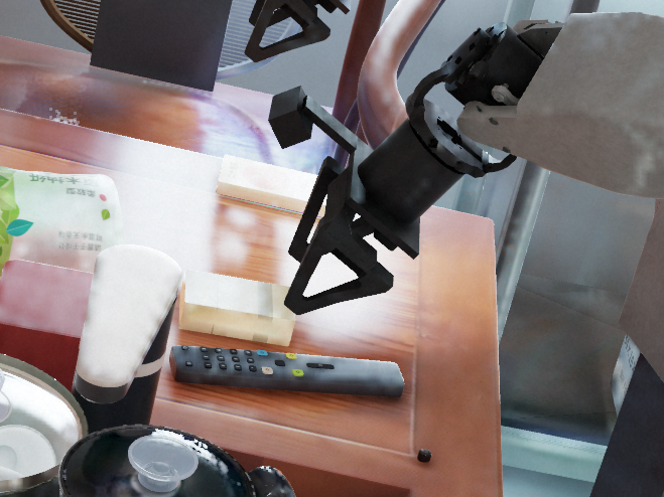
Q: Compare the spot at pixel (563, 316) with the beige cigarette packet located at (262, 309): which one is closer to the camera?
A: The beige cigarette packet located at (262, 309).
Q: Compare the black remote control located at (204, 371) with the kettle lid located at (155, 474): which one is closer to the camera?
A: The kettle lid.
Q: Compare the spot at pixel (208, 67) with the spot at pixel (624, 128): which one is closer to the camera?
A: The spot at pixel (624, 128).
Q: Compare the spot at pixel (119, 40) with the spot at pixel (647, 79): which one is closer to the camera?
A: The spot at pixel (647, 79).
